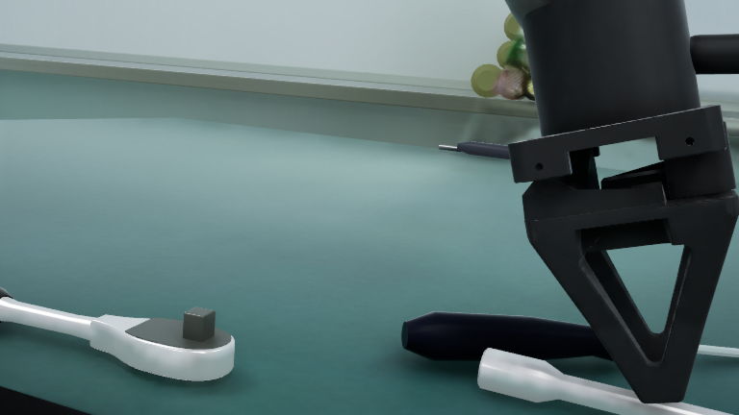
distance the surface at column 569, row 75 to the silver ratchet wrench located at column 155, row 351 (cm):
18.3
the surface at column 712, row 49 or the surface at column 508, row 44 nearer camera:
surface at column 712, row 49
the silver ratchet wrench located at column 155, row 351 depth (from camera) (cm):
28.4
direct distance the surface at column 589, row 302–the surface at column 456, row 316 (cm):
8.1
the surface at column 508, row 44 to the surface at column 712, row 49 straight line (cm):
133.8
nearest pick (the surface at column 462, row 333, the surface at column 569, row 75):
surface at column 569, row 75
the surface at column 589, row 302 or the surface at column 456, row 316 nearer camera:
surface at column 589, row 302
